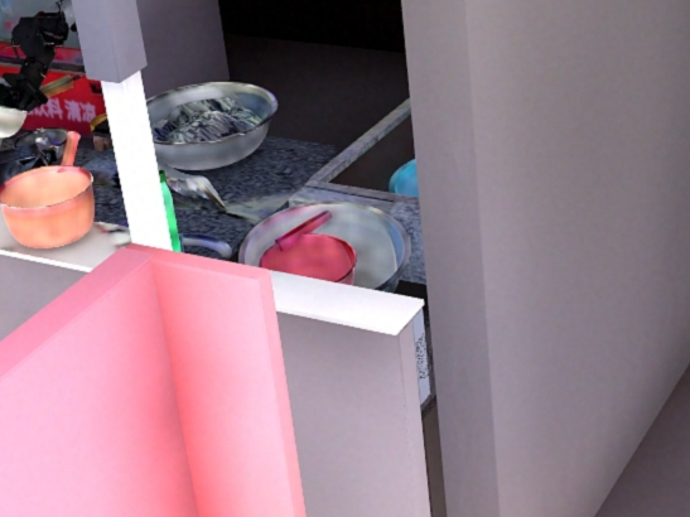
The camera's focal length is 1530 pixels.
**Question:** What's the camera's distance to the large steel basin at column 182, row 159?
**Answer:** 345 cm

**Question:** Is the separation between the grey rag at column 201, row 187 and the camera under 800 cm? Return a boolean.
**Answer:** True

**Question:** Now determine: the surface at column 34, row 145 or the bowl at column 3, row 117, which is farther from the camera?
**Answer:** The surface at column 34, row 145

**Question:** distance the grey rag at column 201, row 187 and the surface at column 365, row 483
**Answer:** 80 cm

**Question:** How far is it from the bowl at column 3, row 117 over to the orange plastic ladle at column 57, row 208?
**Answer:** 33 cm

